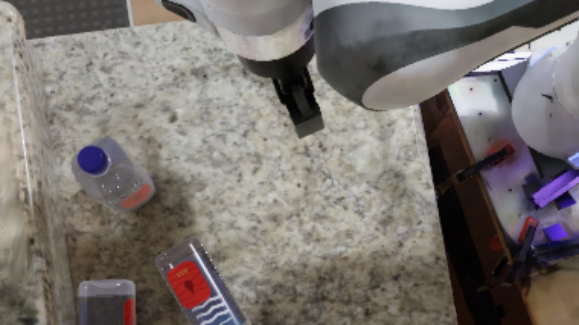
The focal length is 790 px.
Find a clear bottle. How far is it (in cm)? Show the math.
Location: (137, 188)
Edges: (91, 197), (132, 156)
Size in pixels = √((132 − 91)² + (197 − 156)²) = 58 px
Real size ≈ 6.5 cm
Depth = focal length × real size / size in pixels = 790 × 6.5 / 58 = 88.5 cm
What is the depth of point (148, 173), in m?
1.01
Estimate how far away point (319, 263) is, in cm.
101.7
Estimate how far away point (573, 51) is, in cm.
91.5
